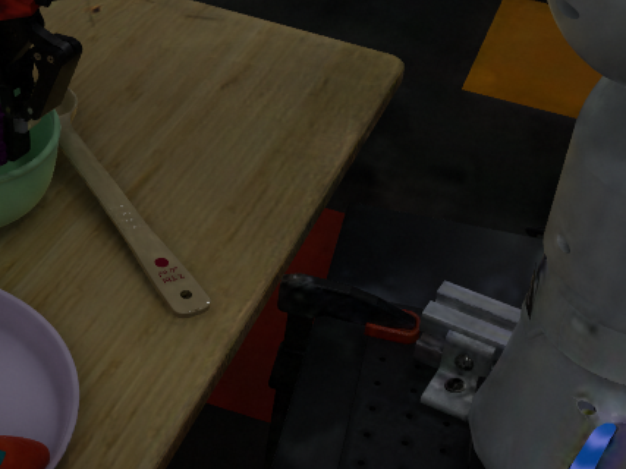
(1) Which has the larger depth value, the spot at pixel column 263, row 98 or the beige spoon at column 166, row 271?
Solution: the spot at pixel column 263, row 98
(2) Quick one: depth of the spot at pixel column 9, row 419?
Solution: 70.9 cm
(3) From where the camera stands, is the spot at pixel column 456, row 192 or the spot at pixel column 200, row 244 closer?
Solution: the spot at pixel column 200, row 244
